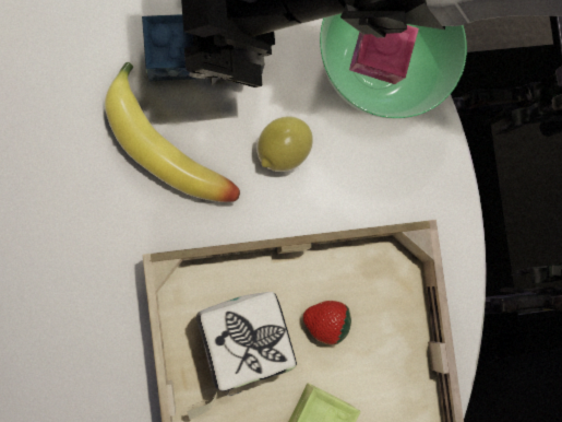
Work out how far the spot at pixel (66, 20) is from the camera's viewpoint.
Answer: The spot at pixel (66, 20) has a depth from the camera of 37.9 inches.
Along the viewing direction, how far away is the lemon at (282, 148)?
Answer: Looking through the camera, the lemon at (282, 148) is about 36.1 inches away.
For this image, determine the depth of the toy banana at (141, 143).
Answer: The toy banana at (141, 143) is at a depth of 36.1 inches.
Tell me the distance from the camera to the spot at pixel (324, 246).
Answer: The spot at pixel (324, 246) sits 37.7 inches from the camera.
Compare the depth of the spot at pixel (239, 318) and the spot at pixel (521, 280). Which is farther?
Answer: When the spot at pixel (239, 318) and the spot at pixel (521, 280) are compared by camera distance, the farther is the spot at pixel (521, 280).
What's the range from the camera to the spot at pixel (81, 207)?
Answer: In this image, the depth of the spot at pixel (81, 207) is roughly 37.2 inches.
